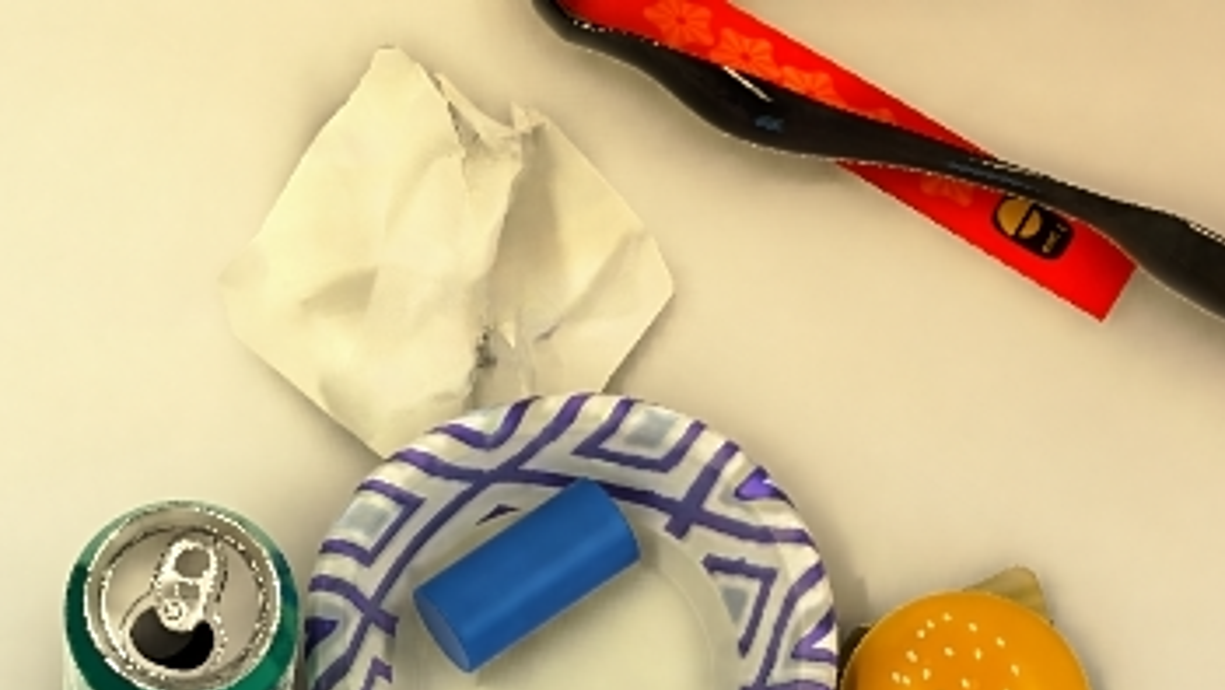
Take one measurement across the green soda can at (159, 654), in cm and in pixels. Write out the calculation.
Actual size ≈ 6.4 cm
Edge pixels: (63, 654), (296, 654)
Size in the image = 296 - 63 = 233 px
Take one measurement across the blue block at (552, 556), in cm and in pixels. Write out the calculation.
Actual size ≈ 6.5 cm
Edge pixels: (433, 637), (621, 511)
Size in the image = √((621 - 433)² + (637 - 511)²) = 226 px
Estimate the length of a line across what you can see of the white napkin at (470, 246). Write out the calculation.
Actual size ≈ 11.0 cm
Edge pixels: (341, 423), (556, 130)
Size in the image = √((556 - 341)² + (423 - 130)²) = 363 px
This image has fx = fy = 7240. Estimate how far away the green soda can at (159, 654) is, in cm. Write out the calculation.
Distance = focal length · actual size / size in the image = 7240 · 6.4 / 233 = 198.9 cm
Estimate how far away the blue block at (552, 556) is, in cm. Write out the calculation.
Distance = focal length · actual size / size in the image = 7240 · 6.5 / 226 = 208.2 cm
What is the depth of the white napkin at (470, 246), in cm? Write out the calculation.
Distance = focal length · actual size / size in the image = 7240 · 11.0 / 363 = 219.4 cm
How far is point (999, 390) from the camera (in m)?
2.12
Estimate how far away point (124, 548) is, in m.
1.99
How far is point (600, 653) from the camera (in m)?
2.10
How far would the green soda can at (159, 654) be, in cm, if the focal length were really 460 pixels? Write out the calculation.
Distance = focal length · actual size / size in the image = 460 · 6.4 / 233 = 12.6 cm
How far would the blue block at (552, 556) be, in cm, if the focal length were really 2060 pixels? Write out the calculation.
Distance = focal length · actual size / size in the image = 2060 · 6.5 / 226 = 59.2 cm
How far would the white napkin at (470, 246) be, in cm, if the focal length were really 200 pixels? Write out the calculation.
Distance = focal length · actual size / size in the image = 200 · 11.0 / 363 = 6.1 cm
